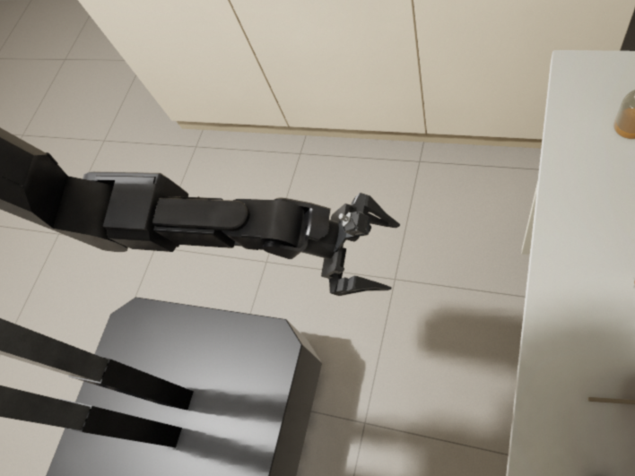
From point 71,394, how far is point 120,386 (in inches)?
30.89

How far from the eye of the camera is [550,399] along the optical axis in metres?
0.64

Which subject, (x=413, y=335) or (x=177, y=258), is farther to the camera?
(x=177, y=258)

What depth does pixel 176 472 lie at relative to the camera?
4.036ft

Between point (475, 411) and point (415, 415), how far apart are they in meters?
0.17

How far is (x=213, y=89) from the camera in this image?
5.951ft

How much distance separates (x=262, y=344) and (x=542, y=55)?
105.7 centimetres

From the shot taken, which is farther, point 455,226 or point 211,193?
point 211,193

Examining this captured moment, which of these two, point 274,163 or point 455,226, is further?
point 274,163

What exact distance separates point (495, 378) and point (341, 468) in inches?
19.63

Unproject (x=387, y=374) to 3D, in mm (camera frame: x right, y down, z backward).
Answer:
(208, 402, -1444)

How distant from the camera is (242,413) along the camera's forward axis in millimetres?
1256

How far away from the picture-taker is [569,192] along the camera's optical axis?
2.529 ft

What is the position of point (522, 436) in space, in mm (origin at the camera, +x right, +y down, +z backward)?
(270, 261, -630)

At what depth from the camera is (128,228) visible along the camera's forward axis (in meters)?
0.75

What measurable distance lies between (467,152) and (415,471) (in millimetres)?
1042

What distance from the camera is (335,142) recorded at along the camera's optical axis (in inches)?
74.46

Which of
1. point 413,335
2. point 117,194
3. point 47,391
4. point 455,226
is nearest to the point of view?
point 117,194

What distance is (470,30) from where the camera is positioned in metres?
1.31

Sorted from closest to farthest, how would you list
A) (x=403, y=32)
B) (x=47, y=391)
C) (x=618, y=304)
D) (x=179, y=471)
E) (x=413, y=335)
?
(x=618, y=304), (x=179, y=471), (x=403, y=32), (x=413, y=335), (x=47, y=391)

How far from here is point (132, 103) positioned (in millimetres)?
2284

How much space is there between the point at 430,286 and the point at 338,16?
812 mm

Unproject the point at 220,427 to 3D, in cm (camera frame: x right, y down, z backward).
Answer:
(-24.5, 47.9, -125.5)
